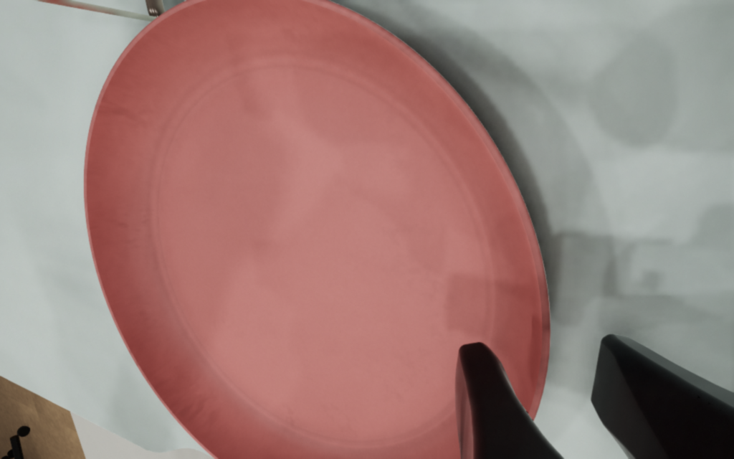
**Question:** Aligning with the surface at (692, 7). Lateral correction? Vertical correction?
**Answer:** Right 3.1 cm and up 9.1 cm

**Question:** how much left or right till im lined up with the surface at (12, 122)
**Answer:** Left 25.0 cm

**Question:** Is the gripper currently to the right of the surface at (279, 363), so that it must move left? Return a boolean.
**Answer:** True

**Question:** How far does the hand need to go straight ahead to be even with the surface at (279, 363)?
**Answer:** About 7.3 cm

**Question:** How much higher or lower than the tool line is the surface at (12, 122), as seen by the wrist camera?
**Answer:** Up 5.6 cm

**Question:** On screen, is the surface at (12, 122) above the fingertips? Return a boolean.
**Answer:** True

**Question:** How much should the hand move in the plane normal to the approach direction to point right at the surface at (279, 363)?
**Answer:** Left 8.4 cm and down 4.5 cm

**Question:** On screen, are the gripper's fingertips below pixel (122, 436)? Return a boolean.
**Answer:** False

